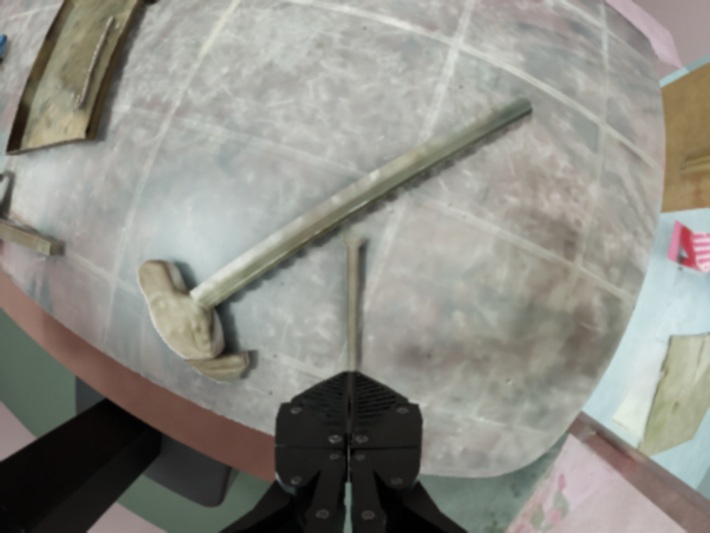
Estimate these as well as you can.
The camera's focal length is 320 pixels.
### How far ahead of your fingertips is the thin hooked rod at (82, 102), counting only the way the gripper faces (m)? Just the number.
0.059

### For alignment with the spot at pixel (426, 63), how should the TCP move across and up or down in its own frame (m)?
right: 0.063, up: 0.241

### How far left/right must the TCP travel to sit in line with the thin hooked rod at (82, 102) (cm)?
left: 28.2

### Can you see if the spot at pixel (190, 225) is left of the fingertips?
Yes

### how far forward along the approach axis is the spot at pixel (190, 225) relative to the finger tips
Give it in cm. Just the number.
7.0

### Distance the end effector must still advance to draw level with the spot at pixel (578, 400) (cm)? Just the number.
7.2

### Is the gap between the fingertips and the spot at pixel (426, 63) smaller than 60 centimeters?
Yes

